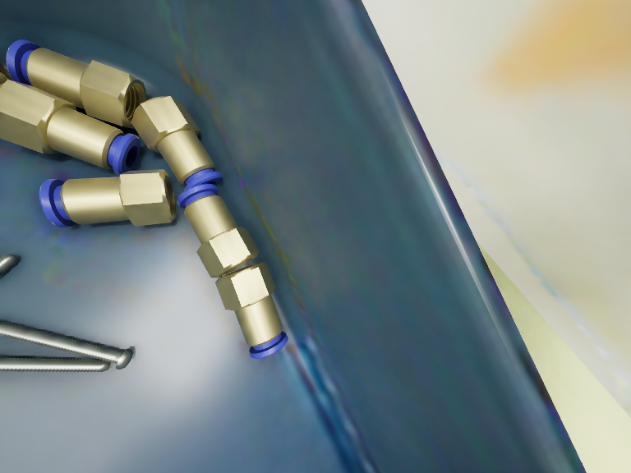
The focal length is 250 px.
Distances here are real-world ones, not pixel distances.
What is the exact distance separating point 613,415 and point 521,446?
0.223 metres

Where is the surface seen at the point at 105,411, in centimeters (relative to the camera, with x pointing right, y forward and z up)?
(-5.6, 6.6, -4.7)

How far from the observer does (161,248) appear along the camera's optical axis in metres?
0.077

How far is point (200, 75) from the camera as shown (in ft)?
0.238

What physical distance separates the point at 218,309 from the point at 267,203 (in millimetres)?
39

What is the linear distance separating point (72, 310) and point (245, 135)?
2.64 inches

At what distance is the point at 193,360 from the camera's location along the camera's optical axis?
0.247ft

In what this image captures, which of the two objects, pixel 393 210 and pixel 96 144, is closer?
pixel 393 210

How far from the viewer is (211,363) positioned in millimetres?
77

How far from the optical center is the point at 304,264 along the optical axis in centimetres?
6.9

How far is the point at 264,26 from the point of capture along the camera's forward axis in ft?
0.153

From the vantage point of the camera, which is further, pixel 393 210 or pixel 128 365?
pixel 128 365

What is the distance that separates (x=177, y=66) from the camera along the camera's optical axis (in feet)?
0.247

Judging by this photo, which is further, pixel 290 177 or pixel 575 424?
pixel 575 424

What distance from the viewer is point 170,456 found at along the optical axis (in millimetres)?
69

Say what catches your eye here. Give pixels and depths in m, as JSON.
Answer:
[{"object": "pipe connector", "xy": [95, 94], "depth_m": 0.066}, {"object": "thin screw", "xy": [50, 366], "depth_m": 0.061}]

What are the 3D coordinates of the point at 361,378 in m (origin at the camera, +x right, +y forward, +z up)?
(0.013, 0.068, -0.040)

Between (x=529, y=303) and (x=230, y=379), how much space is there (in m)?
0.172
